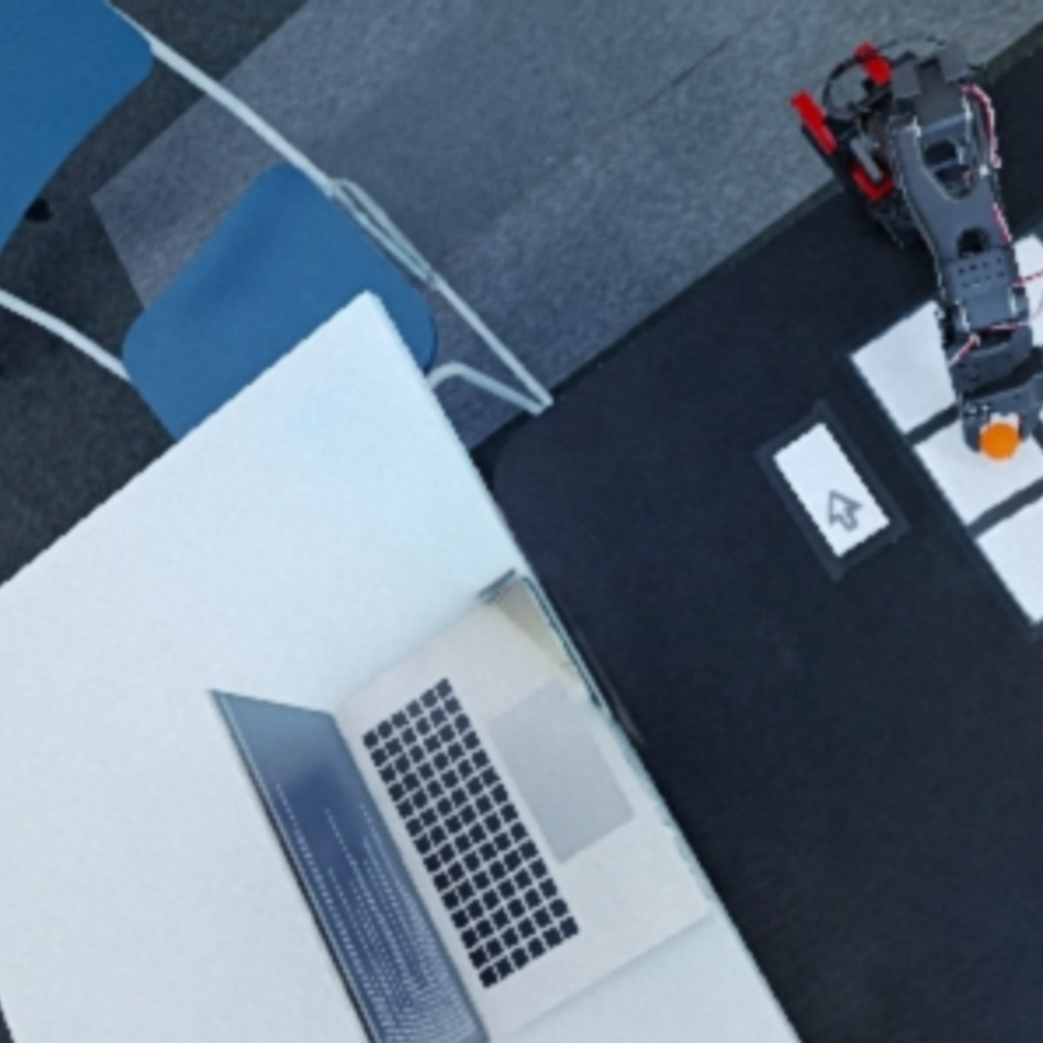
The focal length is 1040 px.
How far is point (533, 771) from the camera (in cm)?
97.5
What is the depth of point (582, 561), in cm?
101.3
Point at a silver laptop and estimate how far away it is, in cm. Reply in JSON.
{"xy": [554, 855], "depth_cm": 95.8}
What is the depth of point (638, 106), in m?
1.878
